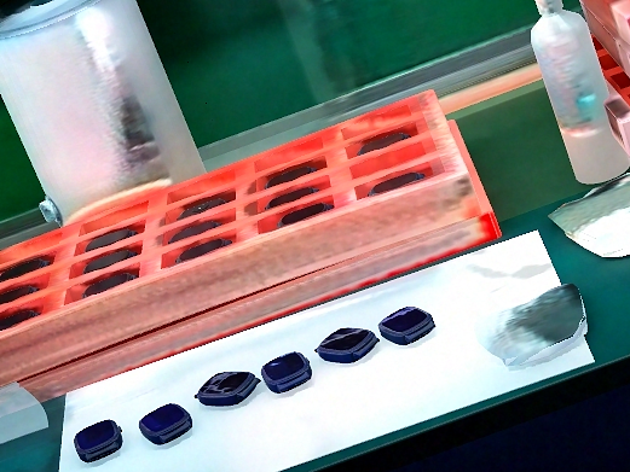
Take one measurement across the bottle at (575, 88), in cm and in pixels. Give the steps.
Physical span ≈ 5.6 cm
Edges: (549, 97), (604, 80)
Apparent span = sqrt((604 - 549)^2 + (97 - 80)^2) = 58 px
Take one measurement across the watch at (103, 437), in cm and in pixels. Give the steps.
Physical span ≈ 4.5 cm
Edges: (76, 450), (122, 430)
Apparent span = sqrt((122 - 76)^2 + (450 - 430)^2) = 50 px
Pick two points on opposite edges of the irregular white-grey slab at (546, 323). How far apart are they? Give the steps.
Physical span ≈ 9.0 cm
Edges: (485, 348), (584, 309)
Apparent span = sqrt((584 - 485)^2 + (348 - 309)^2) = 106 px
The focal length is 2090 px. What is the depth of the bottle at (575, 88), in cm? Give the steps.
Depth = focal length * physical span / apparent span = 2090 * 5.6 / 58 = 201.8 cm
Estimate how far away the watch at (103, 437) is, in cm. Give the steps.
Depth = focal length * physical span / apparent span = 2090 * 4.5 / 50 = 188.1 cm
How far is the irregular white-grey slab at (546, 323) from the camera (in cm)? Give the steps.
Depth = focal length * physical span / apparent span = 2090 * 9.0 / 106 = 177.5 cm
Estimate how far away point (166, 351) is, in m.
1.991
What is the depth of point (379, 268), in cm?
198.1
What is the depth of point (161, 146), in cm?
229.1
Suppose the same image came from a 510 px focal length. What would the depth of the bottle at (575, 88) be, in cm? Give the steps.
Depth = focal length * physical span / apparent span = 510 * 5.6 / 58 = 49.2 cm
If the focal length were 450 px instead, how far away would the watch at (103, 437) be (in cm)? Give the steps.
Depth = focal length * physical span / apparent span = 450 * 4.5 / 50 = 40.5 cm
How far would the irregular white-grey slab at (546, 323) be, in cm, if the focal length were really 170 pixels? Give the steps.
Depth = focal length * physical span / apparent span = 170 * 9.0 / 106 = 14.4 cm
